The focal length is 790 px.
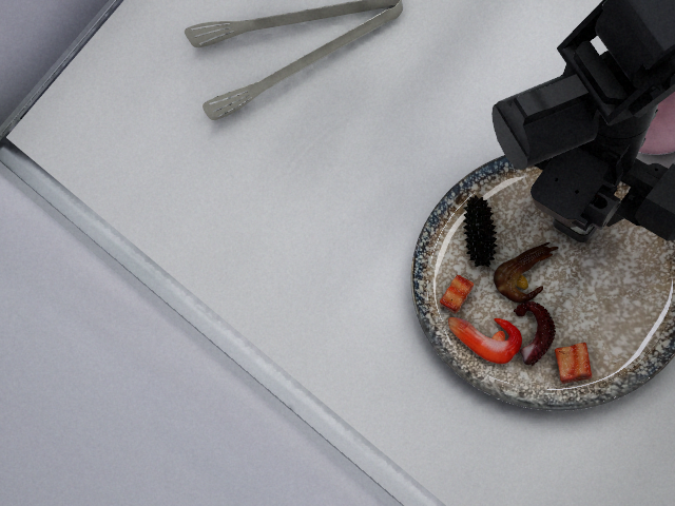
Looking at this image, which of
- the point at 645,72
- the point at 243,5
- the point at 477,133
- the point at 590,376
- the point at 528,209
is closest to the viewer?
the point at 645,72

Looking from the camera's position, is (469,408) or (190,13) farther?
(190,13)

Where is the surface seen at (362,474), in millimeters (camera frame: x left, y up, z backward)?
(-25, -229, -813)

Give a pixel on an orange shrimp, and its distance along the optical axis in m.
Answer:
[508,349], 0.783 m

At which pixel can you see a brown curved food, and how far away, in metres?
[507,275], 0.804 metres

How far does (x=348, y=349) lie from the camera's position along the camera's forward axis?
0.844m

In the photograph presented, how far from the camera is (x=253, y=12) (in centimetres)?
101.0

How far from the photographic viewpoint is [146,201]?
0.958m

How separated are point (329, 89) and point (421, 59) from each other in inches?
4.48

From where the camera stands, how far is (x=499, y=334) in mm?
794

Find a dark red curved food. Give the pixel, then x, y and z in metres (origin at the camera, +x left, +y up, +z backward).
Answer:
(536,349), at (-0.194, -0.094, -0.774)

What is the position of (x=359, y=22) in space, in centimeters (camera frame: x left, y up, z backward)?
(-2.6, 28.3, -96.9)

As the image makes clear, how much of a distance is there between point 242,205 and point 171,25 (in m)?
0.286

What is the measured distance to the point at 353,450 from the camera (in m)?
0.822

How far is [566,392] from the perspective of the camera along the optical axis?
2.511ft

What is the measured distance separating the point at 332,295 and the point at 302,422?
14.0 cm

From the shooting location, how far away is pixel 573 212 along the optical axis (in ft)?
2.185

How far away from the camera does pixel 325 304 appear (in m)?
0.866

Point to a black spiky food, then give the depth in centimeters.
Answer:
[478,247], 81.5 centimeters

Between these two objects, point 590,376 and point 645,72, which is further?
point 590,376

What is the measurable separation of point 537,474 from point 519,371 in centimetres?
9.9
